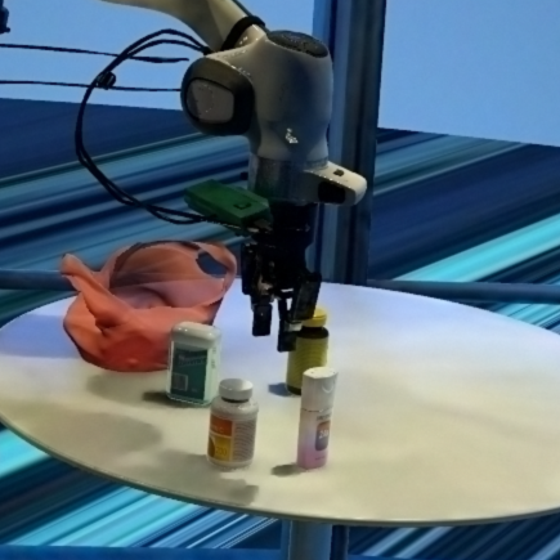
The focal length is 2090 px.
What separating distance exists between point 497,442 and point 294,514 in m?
0.373

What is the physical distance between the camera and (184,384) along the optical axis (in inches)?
102.65

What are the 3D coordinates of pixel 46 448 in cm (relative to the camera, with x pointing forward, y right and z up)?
(243.8, -27.3, -19.7)

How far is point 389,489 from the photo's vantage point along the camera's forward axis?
239.9cm

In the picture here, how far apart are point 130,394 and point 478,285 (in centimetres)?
122.7

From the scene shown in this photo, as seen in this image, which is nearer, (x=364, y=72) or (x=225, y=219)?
(x=225, y=219)

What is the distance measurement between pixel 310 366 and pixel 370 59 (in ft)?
3.324

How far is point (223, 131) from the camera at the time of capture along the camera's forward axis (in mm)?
2325

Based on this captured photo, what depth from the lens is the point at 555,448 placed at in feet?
8.442

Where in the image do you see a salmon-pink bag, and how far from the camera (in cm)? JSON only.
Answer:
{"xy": [111, 309], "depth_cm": 266.8}

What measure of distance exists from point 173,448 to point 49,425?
15.7 centimetres

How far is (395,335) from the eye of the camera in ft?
9.692

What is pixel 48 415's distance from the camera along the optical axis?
2535 mm

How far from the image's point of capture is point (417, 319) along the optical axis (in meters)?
3.033

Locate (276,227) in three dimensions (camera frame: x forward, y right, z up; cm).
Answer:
(230.3, -0.4, 5.8)

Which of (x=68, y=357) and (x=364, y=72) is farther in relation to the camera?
(x=364, y=72)

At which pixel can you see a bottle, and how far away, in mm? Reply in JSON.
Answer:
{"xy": [236, 420], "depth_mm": 2398}

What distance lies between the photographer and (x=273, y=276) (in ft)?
7.702

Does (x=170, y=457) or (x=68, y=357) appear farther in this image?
(x=68, y=357)
